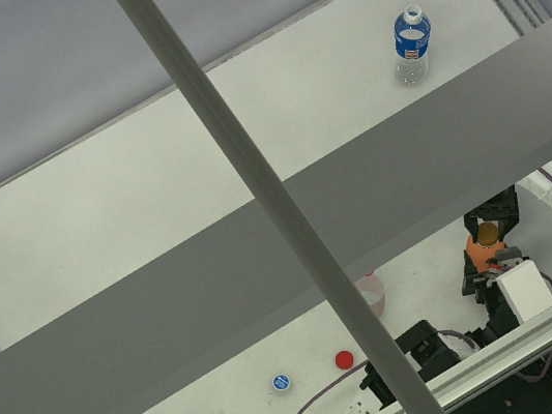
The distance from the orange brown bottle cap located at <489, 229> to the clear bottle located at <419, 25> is 0.38 m.
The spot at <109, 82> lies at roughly 4.57 m from the camera.
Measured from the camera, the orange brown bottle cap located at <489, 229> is 4.41 m away.
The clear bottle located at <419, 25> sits 4.50 m from the camera.
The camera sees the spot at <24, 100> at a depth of 4.46 m.
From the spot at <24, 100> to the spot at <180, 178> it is 0.33 m.
